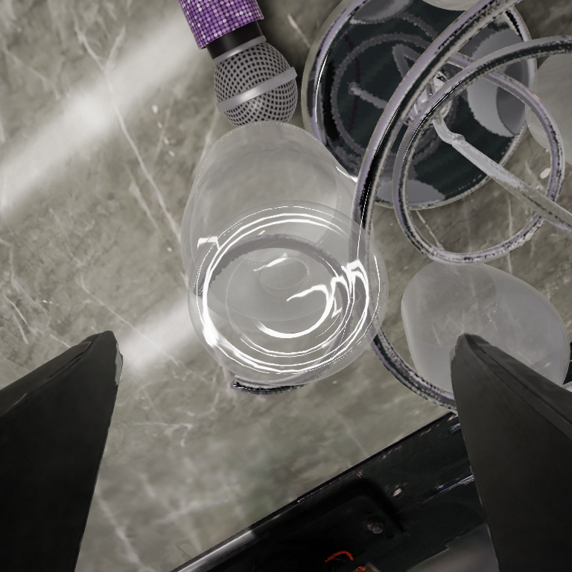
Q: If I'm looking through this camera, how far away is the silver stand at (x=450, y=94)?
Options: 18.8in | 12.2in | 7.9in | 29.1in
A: 7.9in
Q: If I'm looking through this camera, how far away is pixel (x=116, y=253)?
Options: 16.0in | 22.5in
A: 16.0in
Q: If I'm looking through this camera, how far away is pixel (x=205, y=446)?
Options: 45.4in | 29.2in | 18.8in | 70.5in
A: 18.8in
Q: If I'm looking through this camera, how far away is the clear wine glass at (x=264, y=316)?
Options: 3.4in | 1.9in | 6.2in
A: 6.2in
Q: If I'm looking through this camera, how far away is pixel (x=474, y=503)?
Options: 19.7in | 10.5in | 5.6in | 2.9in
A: 19.7in
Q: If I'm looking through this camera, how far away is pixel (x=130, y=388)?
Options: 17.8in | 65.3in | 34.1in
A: 17.8in
